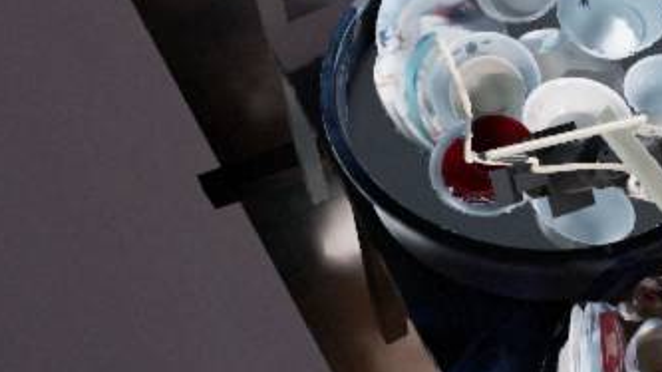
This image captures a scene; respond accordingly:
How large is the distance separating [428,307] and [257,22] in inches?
52.96

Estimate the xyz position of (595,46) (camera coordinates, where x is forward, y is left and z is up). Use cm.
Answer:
(169.0, -37.7, 19.9)

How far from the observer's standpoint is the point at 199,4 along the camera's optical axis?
113.11 inches

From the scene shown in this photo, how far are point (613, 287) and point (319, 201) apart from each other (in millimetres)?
1154

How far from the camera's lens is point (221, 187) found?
2.527 meters

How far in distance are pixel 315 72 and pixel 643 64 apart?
0.514 meters

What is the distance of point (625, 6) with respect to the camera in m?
1.708

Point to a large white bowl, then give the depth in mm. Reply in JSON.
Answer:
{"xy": [599, 28], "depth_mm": 1706}

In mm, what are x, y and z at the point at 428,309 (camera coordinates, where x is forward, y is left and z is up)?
(1632, -133, -169)

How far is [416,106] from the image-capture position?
5.301 ft

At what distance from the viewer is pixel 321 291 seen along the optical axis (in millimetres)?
2440

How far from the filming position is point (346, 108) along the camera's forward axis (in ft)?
5.453

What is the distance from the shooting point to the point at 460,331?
5.280 ft

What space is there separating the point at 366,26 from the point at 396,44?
61 mm

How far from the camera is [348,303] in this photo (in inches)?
95.22
